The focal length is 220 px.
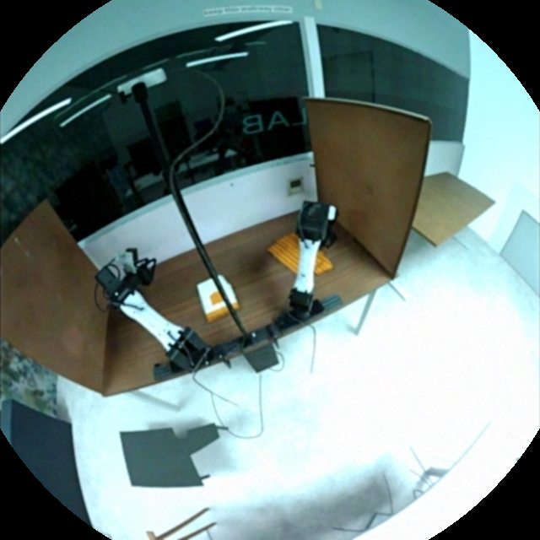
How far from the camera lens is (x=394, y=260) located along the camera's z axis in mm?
908

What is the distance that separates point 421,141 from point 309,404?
5.054 feet

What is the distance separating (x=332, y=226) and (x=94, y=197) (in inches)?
51.28

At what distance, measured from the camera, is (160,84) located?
686 millimetres

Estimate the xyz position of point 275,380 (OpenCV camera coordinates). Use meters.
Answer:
(0.039, 0.786, 1.404)

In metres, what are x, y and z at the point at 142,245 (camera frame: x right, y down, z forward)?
(-0.801, -0.151, 1.184)

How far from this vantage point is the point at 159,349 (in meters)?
0.875

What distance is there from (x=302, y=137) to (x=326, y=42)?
703 millimetres

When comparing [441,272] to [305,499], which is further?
[441,272]

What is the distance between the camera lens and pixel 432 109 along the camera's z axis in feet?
4.129

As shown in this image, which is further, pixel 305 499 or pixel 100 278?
pixel 305 499

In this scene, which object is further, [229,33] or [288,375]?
[288,375]

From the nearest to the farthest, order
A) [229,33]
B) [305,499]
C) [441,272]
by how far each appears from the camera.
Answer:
[229,33]
[305,499]
[441,272]

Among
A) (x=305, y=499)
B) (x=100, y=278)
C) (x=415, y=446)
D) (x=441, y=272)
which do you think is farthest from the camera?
(x=441, y=272)

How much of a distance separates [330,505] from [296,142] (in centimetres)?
232.0

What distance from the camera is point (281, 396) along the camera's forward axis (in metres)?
1.312

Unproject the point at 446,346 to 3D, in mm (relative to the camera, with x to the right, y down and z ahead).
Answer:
(1454, 628, 1276)

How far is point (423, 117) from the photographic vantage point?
0.405 m

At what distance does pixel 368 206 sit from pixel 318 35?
1.117m

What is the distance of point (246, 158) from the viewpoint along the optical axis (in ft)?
3.782

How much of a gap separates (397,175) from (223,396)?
1.668m

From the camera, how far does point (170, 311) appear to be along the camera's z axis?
1.022 meters

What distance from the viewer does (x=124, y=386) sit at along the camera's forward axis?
74.5 centimetres
